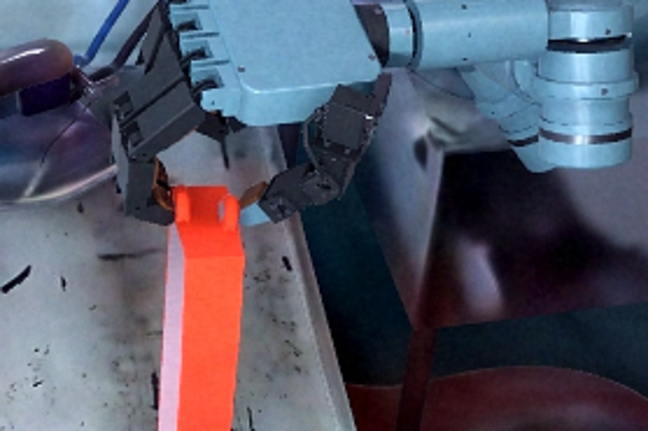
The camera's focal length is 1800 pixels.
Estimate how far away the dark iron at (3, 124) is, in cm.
152.4
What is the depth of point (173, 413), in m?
1.275
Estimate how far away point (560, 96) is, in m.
1.167
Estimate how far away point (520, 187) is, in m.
1.731
